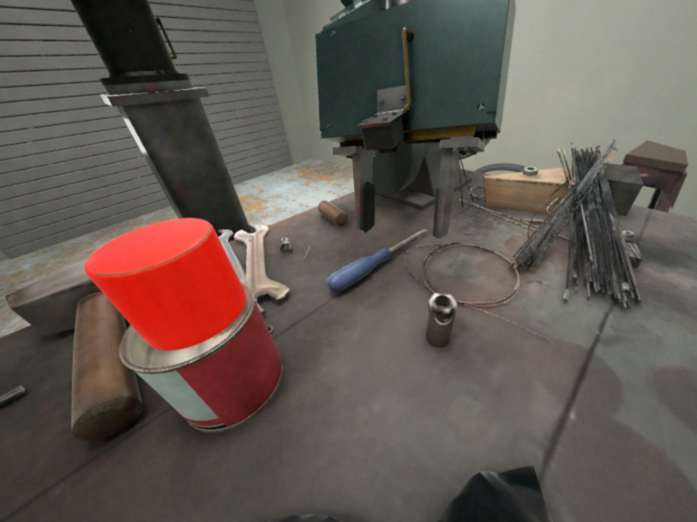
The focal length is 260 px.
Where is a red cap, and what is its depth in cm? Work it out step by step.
Position in the image: (196, 294)
Edges: (138, 229), (196, 344)
Apparent size = √((196 - 138)² + (344 - 229)²) = 129 px
Physical size ≈ 7.1 cm
Distance from the camera = focal length · physical size / apparent size = 260 · 7.1 / 129 = 14.3 cm
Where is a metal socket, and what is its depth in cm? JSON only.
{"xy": [443, 313], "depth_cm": 19.4}
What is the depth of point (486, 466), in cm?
15.4
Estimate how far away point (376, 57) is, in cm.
20.3
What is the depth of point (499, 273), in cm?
29.1
